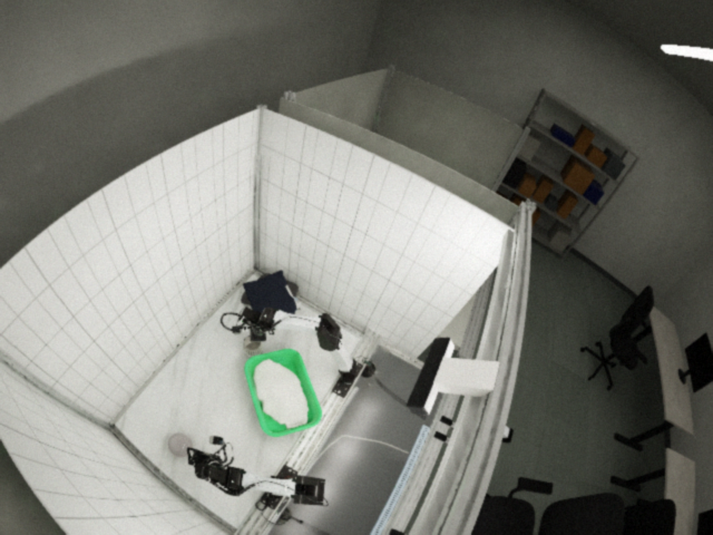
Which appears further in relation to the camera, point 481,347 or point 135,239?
point 135,239

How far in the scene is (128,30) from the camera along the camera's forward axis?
1080 millimetres

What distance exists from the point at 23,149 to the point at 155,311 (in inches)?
47.71

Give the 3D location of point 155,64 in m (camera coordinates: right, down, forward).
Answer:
(-1.257, -1.271, 1.400)

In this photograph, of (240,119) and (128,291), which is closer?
(128,291)

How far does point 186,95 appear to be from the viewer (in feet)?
5.88

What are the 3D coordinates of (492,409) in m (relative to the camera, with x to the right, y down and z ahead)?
(0.216, 0.225, 0.433)

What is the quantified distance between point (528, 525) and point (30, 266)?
2.55 meters

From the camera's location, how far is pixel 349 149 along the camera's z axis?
3.352ft

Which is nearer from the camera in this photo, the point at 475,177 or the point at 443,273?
the point at 443,273

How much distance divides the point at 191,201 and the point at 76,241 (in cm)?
45.9

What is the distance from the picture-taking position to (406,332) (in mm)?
1512

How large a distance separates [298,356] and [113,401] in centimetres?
89.2

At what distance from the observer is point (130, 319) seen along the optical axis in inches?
37.83

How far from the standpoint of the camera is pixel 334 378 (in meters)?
1.43

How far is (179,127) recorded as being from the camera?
75.32 inches

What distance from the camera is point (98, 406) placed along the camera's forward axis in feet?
2.97
